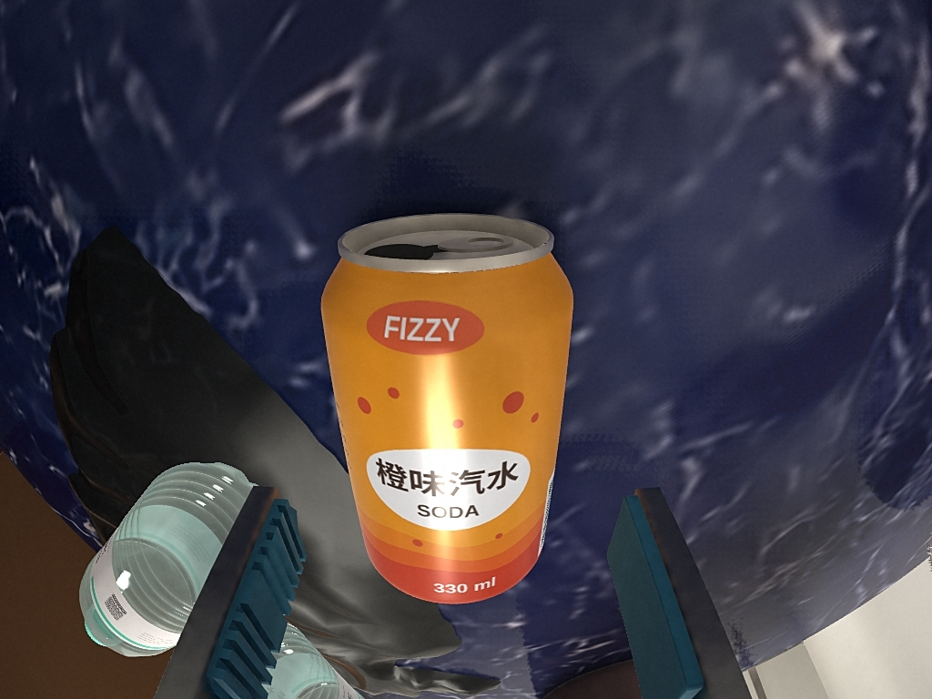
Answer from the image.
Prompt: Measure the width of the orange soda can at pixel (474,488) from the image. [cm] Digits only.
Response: 5.7

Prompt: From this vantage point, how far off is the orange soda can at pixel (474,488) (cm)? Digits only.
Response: 11.1

